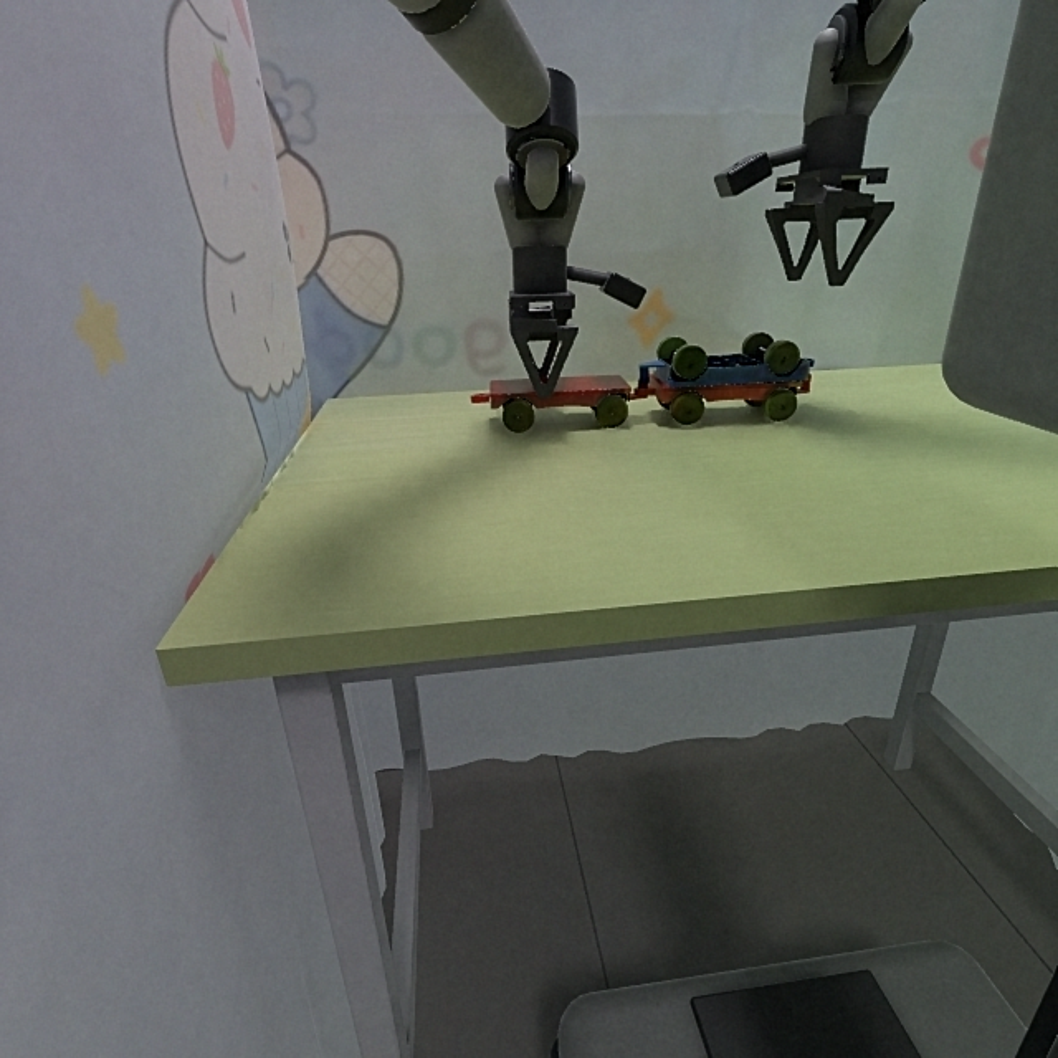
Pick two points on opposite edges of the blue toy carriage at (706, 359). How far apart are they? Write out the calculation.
Real span ≈ 16.2 cm
Endpoints: (643, 362), (799, 356)
Span in pixels = √((799 − 643)² + (362 − 356)²) = 156 px
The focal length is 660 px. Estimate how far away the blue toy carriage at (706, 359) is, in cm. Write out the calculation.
Distance from the camera = focal length × real span / span in pixels = 660 × 16.2 / 156 = 68.5 cm
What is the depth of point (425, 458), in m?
0.644
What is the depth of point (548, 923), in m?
0.979
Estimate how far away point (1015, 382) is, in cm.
24.6
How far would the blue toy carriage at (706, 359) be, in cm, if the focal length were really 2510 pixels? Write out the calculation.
Distance from the camera = focal length × real span / span in pixels = 2510 × 16.2 / 156 = 260.7 cm
